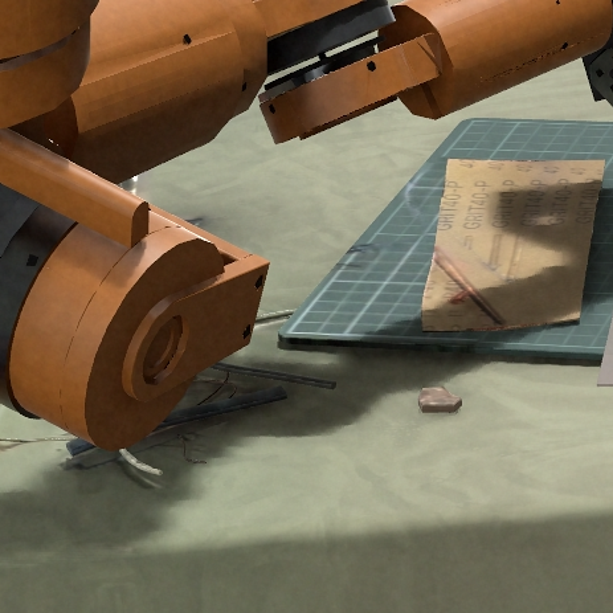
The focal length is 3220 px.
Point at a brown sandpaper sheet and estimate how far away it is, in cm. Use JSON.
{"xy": [491, 233], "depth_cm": 149.7}
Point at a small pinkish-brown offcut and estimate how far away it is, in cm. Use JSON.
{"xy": [446, 400], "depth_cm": 133.0}
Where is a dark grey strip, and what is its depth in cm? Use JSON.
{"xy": [272, 395], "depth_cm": 134.8}
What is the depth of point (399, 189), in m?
1.586
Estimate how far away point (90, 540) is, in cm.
123.6
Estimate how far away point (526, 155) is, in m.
1.606
